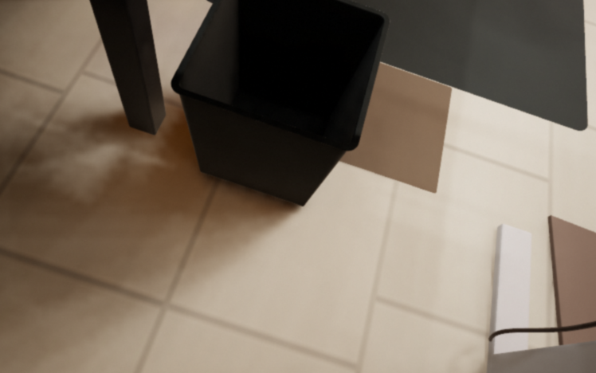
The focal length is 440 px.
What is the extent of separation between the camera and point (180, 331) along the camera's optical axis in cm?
65.2

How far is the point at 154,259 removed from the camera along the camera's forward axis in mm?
690

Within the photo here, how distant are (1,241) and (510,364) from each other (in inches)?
30.96

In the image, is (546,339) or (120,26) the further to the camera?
(546,339)

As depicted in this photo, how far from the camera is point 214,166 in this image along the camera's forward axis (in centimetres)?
71.3

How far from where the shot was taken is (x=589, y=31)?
111.9 centimetres

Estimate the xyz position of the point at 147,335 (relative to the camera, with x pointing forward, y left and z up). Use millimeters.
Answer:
(642, 222, -220)

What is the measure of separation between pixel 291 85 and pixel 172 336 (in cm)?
46.9

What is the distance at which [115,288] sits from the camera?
0.66 meters

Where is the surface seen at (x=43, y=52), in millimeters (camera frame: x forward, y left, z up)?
(813, 475, 250)

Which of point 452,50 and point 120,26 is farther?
point 452,50

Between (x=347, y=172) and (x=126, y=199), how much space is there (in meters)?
0.39

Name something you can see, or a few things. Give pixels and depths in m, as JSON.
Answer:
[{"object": "waste bin", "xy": [266, 127], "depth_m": 0.547}]

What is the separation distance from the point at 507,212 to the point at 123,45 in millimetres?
727

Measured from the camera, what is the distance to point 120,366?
61.9 cm

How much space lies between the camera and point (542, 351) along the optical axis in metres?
0.59

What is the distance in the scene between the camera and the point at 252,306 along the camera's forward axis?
0.69 metres

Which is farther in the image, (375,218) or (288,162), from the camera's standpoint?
(375,218)
